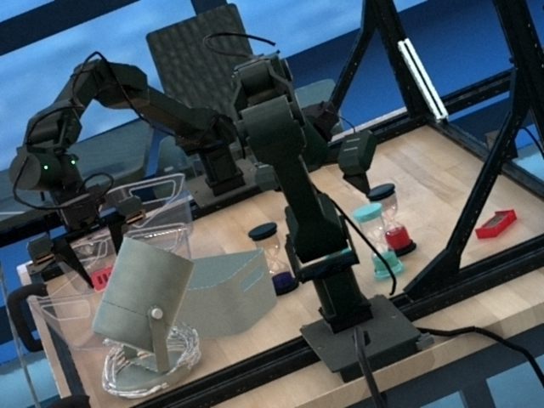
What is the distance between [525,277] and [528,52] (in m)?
0.304

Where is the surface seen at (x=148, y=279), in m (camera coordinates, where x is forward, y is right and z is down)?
(2.998, -0.171, 0.104)

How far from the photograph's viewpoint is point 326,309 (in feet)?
9.572

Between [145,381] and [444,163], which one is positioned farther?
[444,163]

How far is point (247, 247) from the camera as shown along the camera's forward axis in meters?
3.522

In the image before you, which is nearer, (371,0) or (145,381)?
(145,381)

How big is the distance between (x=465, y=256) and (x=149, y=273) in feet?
1.498

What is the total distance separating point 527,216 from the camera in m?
3.164

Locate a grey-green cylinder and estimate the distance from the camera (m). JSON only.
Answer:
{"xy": [146, 289], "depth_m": 2.996}

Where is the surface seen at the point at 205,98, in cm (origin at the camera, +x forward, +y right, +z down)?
(452.9, -13.9, -22.1)

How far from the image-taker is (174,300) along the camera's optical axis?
3.020 m

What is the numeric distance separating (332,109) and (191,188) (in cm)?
87.8

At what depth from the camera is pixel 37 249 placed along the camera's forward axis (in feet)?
10.699

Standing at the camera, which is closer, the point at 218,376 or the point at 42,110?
the point at 218,376

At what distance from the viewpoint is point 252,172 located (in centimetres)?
386.6

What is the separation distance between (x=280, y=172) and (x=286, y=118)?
0.104 meters

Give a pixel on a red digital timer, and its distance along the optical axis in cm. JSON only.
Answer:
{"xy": [501, 223], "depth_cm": 313.3}

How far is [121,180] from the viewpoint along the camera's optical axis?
4.285 metres

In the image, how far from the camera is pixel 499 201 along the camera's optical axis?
3.279 meters
